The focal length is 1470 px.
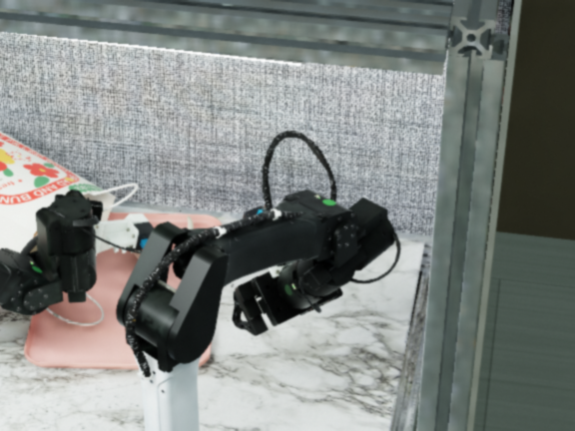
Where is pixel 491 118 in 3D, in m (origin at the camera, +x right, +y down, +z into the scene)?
(0.143, -0.068, 1.031)

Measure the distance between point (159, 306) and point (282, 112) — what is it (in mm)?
841

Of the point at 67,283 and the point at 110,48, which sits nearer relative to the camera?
the point at 67,283

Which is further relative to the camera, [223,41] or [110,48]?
[110,48]

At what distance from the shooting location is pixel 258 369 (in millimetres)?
2105

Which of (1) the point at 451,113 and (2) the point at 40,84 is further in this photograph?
(2) the point at 40,84

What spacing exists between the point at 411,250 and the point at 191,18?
1390 mm

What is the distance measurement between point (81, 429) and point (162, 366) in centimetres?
46.5

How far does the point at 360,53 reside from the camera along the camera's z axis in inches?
38.91

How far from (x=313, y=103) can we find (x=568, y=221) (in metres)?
1.50

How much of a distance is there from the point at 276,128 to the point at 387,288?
1.061ft

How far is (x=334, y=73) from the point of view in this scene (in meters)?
2.29

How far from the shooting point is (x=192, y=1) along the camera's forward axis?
3.312 feet

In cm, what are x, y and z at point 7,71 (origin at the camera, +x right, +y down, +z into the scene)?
(-45.6, -23.5, 240.1)

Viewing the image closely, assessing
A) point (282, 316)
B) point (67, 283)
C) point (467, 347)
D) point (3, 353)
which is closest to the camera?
point (467, 347)

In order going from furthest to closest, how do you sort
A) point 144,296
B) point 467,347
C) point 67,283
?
point 67,283 > point 144,296 > point 467,347

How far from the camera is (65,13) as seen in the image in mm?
1011

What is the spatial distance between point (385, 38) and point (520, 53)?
8.227ft

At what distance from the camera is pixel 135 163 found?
2450 millimetres

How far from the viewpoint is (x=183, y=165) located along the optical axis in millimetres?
2435

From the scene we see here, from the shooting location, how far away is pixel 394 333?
2.18m

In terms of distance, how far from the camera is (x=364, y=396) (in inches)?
81.14

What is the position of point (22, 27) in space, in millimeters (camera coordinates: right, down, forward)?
(-184, -131, 1023)
